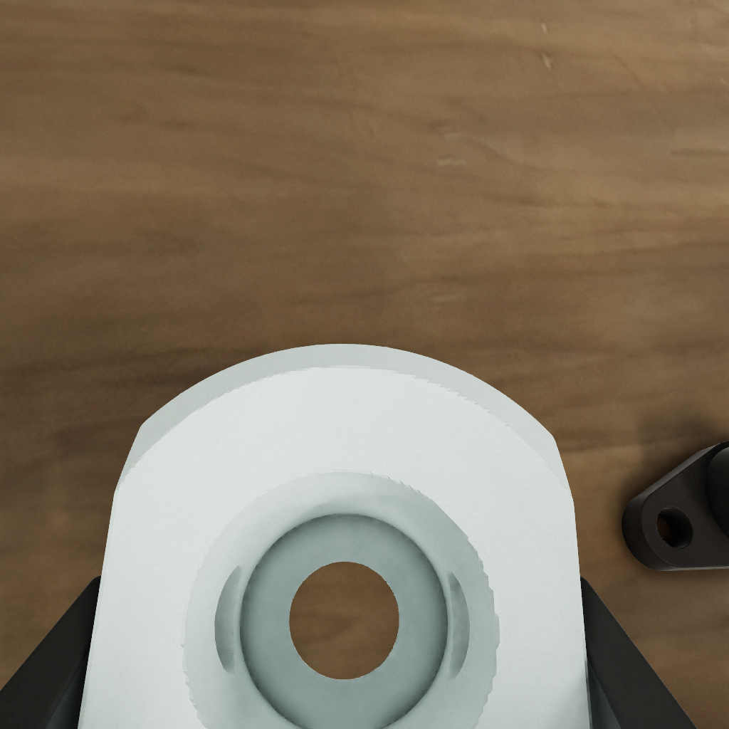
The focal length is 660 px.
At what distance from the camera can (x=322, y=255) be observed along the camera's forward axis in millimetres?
273

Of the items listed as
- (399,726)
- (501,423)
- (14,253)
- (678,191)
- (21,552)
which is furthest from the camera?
(678,191)

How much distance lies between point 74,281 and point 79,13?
136mm

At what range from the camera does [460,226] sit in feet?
0.967

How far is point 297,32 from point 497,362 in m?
0.188

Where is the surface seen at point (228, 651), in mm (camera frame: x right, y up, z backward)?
(-27, -57, -130)

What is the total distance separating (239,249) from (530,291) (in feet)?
0.417

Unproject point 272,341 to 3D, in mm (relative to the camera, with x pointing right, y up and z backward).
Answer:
(-36, 9, -253)

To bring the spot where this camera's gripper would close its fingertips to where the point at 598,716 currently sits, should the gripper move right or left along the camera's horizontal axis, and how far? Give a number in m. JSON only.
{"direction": "right", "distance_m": 0.039}

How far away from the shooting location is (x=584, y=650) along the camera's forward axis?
0.095 metres

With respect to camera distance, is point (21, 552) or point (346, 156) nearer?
point (21, 552)

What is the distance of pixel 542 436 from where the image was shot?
110mm

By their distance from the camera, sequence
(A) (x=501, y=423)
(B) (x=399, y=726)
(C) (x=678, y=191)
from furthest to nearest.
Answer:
(C) (x=678, y=191)
(B) (x=399, y=726)
(A) (x=501, y=423)

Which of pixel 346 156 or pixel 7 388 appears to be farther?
pixel 346 156

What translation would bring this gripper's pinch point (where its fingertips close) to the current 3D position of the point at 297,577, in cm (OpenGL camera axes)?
(-0.9, -0.9, -3.4)

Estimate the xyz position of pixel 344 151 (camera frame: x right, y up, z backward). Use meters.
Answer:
(-0.009, 0.096, -0.296)

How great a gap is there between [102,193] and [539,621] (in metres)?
0.235

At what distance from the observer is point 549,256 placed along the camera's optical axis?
300mm

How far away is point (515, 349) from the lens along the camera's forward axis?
276mm

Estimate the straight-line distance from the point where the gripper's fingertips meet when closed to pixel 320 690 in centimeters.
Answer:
4.0

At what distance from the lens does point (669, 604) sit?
24.8 cm

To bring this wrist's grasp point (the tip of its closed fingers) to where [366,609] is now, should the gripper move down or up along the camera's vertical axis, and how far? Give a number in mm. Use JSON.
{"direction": "down", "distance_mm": 44}

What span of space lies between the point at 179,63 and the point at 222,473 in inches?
9.93

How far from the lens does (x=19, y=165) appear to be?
0.845ft

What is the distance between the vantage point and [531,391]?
27.0 cm

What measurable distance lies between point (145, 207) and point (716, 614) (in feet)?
0.897
